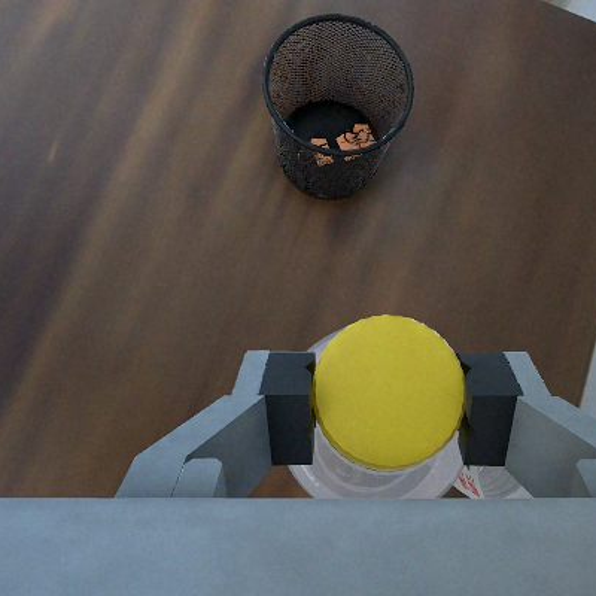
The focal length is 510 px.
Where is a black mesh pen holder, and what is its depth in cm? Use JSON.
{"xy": [318, 115], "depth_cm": 40.5}
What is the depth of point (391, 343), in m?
0.10
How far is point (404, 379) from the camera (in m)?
0.10
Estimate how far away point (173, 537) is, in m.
0.06
